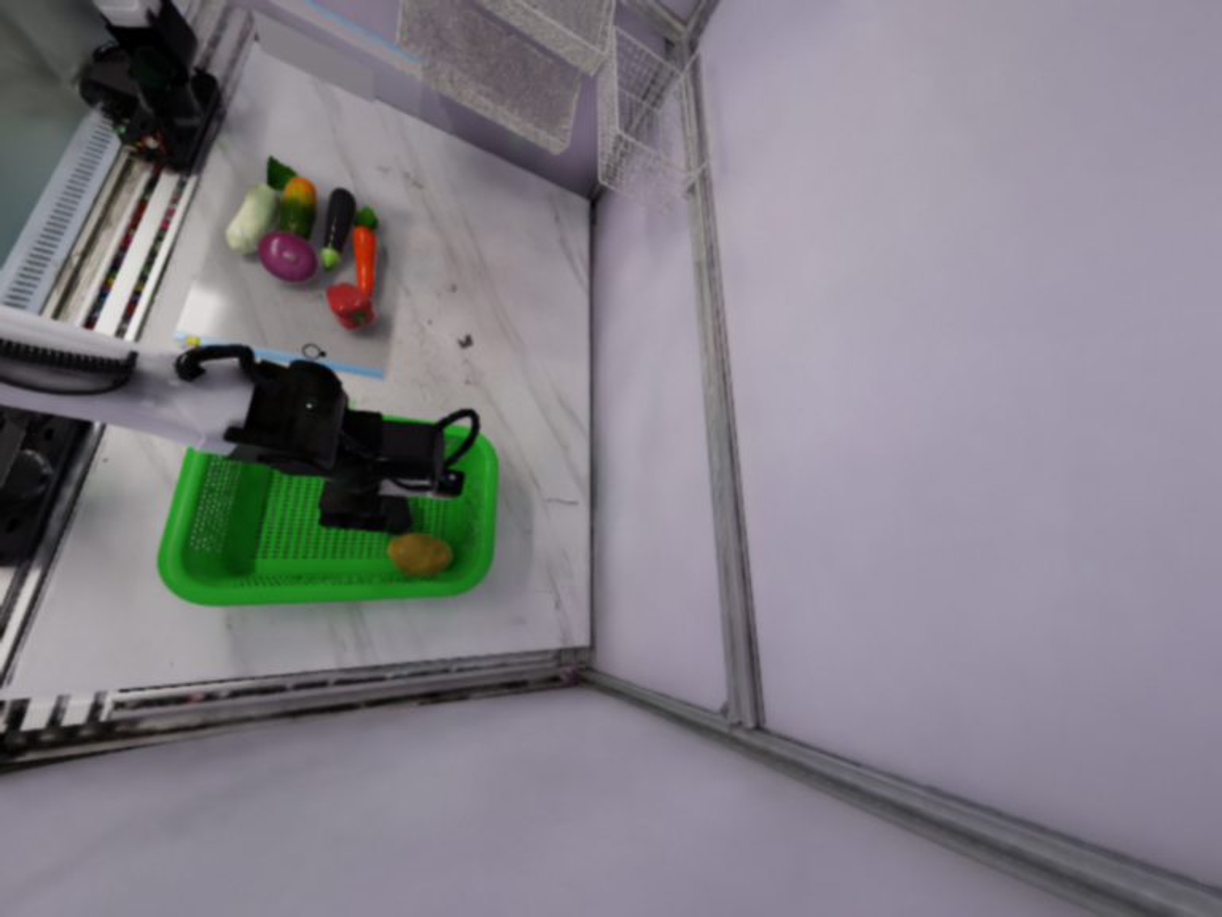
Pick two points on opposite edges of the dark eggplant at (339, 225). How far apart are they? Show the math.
Actual size ≈ 14.3 cm
Edge pixels: (335, 265), (343, 188)
Size in the image = √((343 - 335)² + (265 - 188)²) = 77 px
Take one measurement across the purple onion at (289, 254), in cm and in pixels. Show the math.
Actual size ≈ 7.6 cm
Edge pixels: (274, 276), (301, 237)
Size in the image = √((301 - 274)² + (276 - 237)²) = 47 px
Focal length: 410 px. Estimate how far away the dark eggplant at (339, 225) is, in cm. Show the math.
Depth = focal length · actual size / size in the image = 410 · 14.3 / 77 = 76.1 cm
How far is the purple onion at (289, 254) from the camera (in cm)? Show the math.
Depth = focal length · actual size / size in the image = 410 · 7.6 / 47 = 66.3 cm
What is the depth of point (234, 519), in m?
0.56
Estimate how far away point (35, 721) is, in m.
0.46
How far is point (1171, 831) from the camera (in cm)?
21.5
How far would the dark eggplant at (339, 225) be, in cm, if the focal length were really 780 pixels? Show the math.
Depth = focal length · actual size / size in the image = 780 · 14.3 / 77 = 144.9 cm
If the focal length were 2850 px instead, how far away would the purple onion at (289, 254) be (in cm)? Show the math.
Depth = focal length · actual size / size in the image = 2850 · 7.6 / 47 = 460.9 cm
